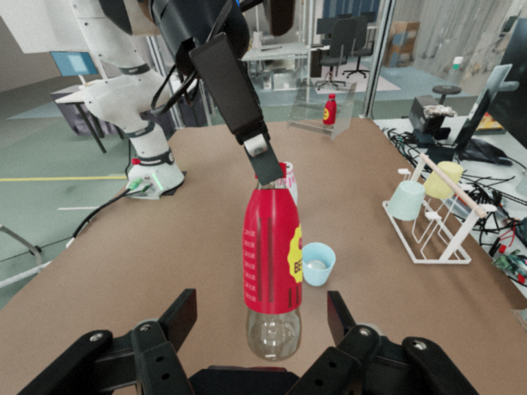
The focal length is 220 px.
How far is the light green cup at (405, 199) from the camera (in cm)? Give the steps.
Physical span ≈ 10.3 cm
Endpoints: (399, 219), (412, 181)
Span in the image = sqrt((412 - 399)^2 + (219 - 181)^2) = 40 px
Distance = focal length * physical span / span in the image = 220 * 10.3 / 40 = 56.6 cm
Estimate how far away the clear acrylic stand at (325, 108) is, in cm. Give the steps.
Physical span ≈ 31.6 cm
Endpoints: (293, 102), (351, 113)
Span in the image = sqrt((351 - 293)^2 + (113 - 102)^2) = 59 px
Distance = focal length * physical span / span in the image = 220 * 31.6 / 59 = 117.8 cm
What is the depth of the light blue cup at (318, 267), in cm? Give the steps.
Physical span ≈ 10.0 cm
Endpoints: (318, 242), (318, 285)
Span in the image = 285 - 242 = 43 px
Distance = focal length * physical span / span in the image = 220 * 10.0 / 43 = 51.2 cm
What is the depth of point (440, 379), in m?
0.073
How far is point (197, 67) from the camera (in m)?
0.144
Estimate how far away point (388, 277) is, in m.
0.540
